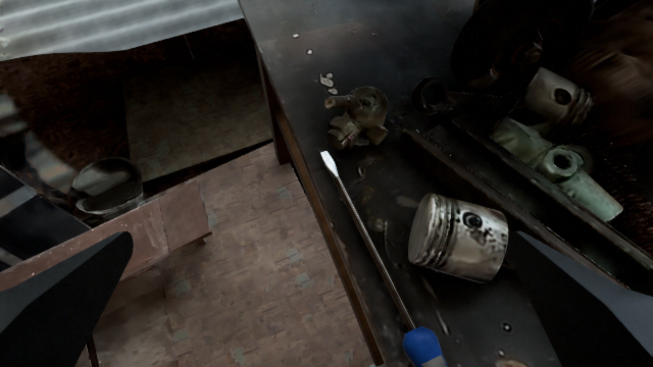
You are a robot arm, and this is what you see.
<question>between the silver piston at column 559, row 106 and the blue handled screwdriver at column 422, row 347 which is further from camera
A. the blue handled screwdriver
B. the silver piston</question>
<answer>B.</answer>
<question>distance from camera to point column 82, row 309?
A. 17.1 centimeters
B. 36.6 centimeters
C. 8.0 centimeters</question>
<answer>C.</answer>
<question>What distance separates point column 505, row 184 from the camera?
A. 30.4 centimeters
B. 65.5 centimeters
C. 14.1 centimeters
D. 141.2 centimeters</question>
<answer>A.</answer>
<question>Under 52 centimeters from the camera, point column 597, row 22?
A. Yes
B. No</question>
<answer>A.</answer>
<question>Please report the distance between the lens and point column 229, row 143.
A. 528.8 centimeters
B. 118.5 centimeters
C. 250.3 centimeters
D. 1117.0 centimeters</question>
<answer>B.</answer>
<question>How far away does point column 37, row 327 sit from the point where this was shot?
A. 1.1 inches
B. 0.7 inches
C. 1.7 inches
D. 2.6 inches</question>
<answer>D.</answer>
